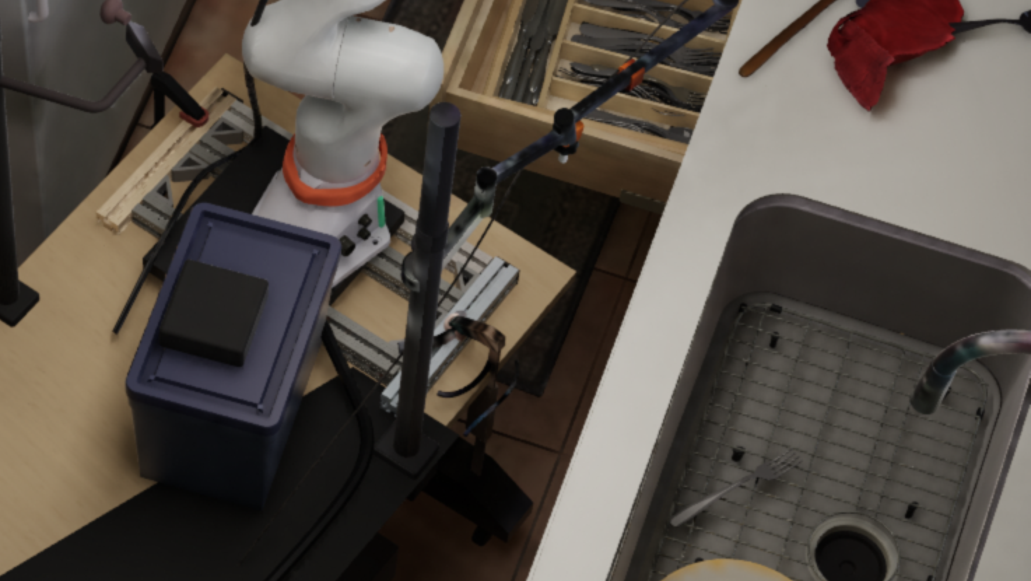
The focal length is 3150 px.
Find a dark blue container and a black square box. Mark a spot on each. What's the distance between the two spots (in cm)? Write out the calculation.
Dark blue container: at (213, 238), depth ≈ 400.9 cm
Black square box: at (200, 298), depth ≈ 391.1 cm
Offset across the image ≈ 7.9 cm
Depth offset = 400.9 - 391.1 = 9.8 cm
Straight-line distance = √(offset across the image² + depth offset²) = √(7.9² + 9.8²) = 12.6 cm
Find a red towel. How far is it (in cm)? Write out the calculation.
Position in the image: (896, 34)
Edges: (867, 2), (914, 58)
Size in pixels = √((914 - 867)² + (58 - 2)²) = 73 px
Real size ≈ 10.1 cm
Depth = focal length · real size / size in pixels = 3150 · 10.1 / 73 = 435.8 cm
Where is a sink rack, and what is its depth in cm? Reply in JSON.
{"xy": [979, 417], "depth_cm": 419.8}
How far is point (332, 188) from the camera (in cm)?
412.1
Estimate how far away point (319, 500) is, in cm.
407.8
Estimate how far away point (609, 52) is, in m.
4.42
